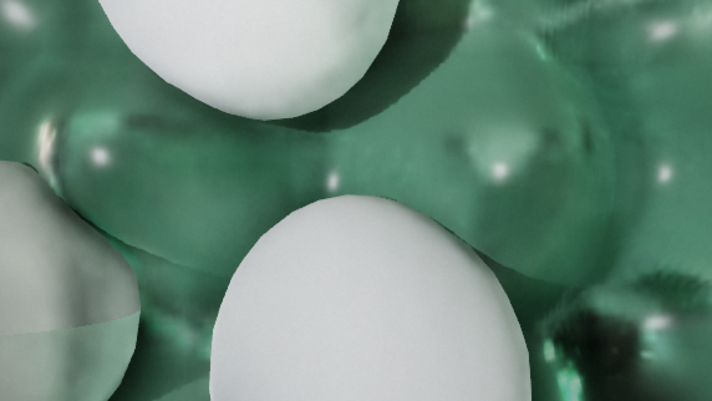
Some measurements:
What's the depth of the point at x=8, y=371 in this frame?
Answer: 9.8cm
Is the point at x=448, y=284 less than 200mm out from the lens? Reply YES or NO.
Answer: YES
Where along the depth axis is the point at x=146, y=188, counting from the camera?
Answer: 10.8cm
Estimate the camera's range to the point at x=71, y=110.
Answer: 11.3cm
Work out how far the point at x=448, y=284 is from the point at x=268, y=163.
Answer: 3.7cm
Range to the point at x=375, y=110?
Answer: 13.6cm
